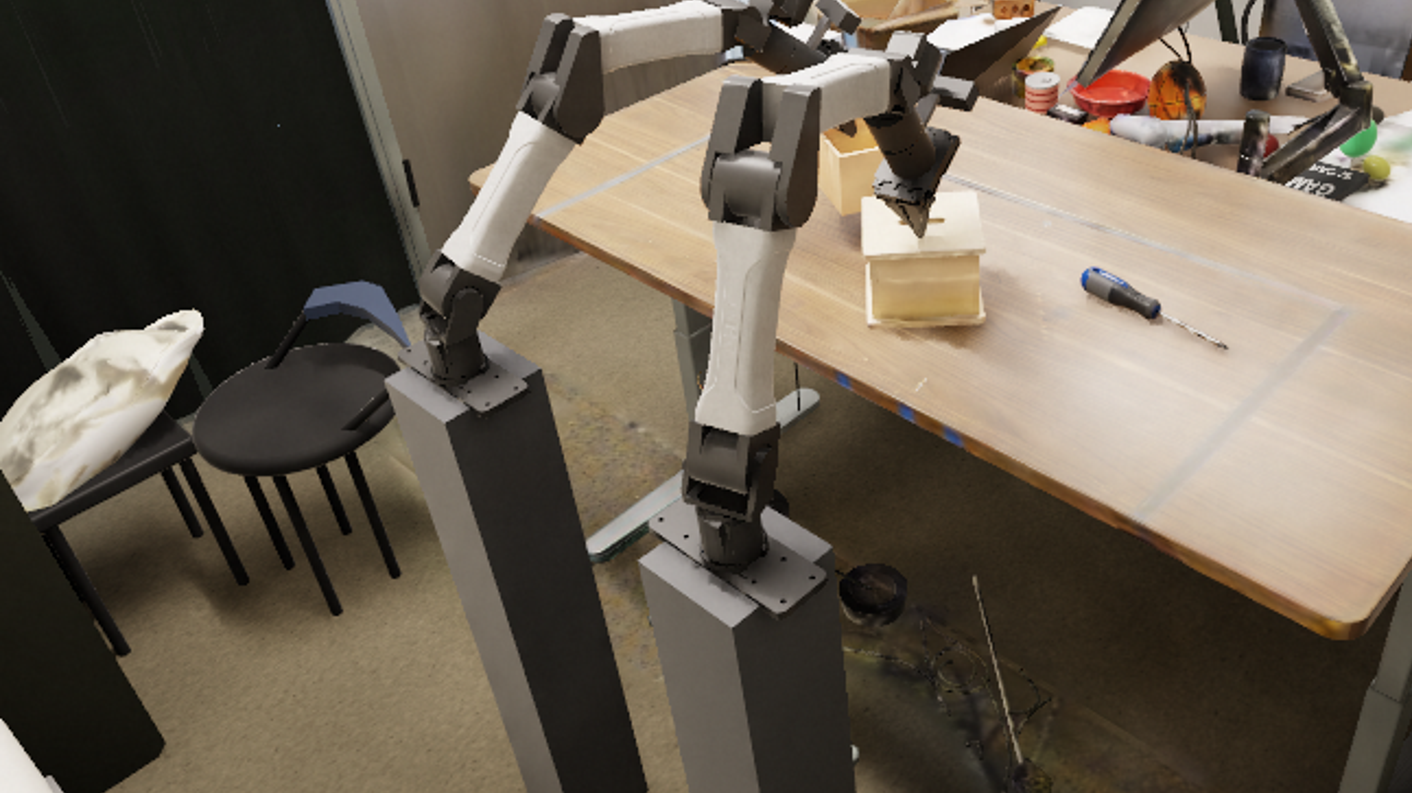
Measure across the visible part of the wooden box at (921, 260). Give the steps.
Actual size ≈ 13.6 cm
Opposite edges: (867, 264), (979, 257)
Apparent size = √((979 − 867)² + (264 − 257)²) = 112 px
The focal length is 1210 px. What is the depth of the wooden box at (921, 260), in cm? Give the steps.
Distance = focal length × actual size ÷ apparent size = 1210 × 13.6 ÷ 112 = 146.9 cm
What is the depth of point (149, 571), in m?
2.527
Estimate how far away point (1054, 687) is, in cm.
213.4
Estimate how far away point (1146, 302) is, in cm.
149.8
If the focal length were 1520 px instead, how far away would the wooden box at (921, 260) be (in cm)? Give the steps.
Distance = focal length × actual size ÷ apparent size = 1520 × 13.6 ÷ 112 = 184.6 cm
